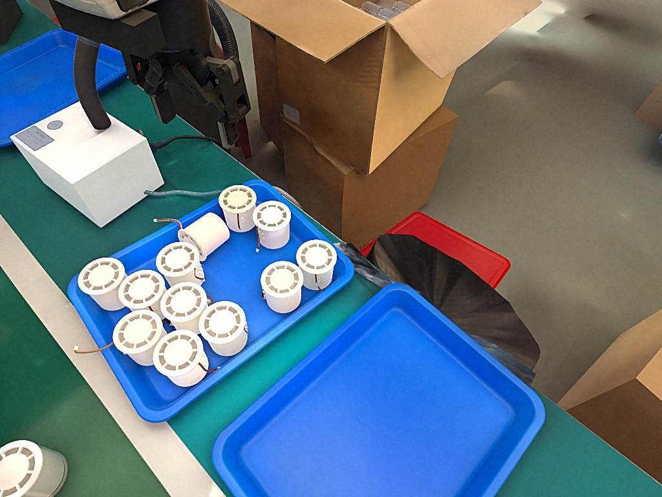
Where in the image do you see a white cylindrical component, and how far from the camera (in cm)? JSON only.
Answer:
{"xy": [207, 238], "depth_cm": 58.4}

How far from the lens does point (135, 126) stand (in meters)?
0.79

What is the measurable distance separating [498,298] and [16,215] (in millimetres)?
781

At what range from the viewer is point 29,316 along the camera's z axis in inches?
22.00

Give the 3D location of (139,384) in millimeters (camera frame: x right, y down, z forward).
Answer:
(-233, 166, 488)

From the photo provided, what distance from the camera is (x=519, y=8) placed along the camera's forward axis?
97.0cm

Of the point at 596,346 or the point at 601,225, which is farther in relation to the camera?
the point at 601,225

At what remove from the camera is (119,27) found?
308 millimetres

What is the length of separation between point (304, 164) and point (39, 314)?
936mm

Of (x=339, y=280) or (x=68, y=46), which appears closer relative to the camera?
(x=339, y=280)

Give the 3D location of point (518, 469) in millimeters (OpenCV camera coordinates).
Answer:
(222, 261, 474)

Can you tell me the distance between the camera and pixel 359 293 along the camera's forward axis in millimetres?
599

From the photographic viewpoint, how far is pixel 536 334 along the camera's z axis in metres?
1.38

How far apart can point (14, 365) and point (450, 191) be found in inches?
62.71

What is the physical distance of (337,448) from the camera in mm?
473

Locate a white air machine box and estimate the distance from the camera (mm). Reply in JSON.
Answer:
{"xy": [102, 165], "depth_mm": 581}

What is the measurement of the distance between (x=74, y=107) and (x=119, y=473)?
552 millimetres

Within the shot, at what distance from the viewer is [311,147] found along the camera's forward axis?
1247 millimetres

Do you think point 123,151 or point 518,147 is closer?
point 123,151
